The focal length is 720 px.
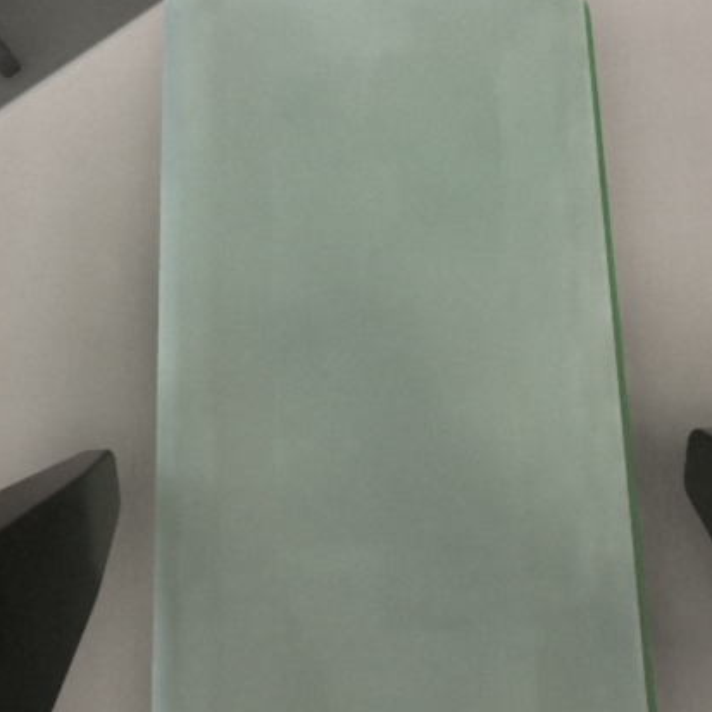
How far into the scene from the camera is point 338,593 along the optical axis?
0.297 ft

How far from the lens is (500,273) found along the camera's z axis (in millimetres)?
96

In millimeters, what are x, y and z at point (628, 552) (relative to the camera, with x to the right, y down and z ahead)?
(35, 25, 96)

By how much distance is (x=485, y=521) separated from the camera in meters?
0.092

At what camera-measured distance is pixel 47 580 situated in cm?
8.4

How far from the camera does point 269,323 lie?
0.093m

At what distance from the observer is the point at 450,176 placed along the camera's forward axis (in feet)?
0.318

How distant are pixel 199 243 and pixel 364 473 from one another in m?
0.037

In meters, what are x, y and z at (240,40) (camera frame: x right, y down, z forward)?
(-0.016, -0.045, 0.098)

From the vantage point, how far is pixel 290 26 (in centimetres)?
9.8

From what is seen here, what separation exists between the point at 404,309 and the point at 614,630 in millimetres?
47

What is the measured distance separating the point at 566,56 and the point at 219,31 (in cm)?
4.9

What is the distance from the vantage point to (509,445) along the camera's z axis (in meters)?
0.093

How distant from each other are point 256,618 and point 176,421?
2.6 centimetres

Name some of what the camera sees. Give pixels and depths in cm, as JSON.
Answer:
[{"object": "green rectangular block", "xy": [454, 623], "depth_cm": 9.1}]
